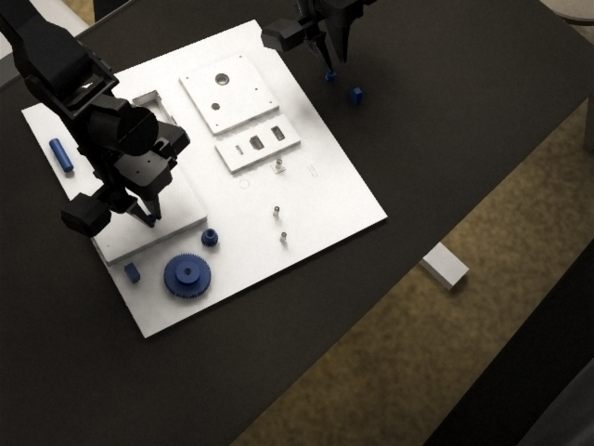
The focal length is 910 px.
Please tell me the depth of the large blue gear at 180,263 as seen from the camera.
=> 120 cm
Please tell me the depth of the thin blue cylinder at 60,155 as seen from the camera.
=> 125 cm
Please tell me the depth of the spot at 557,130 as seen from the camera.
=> 237 cm
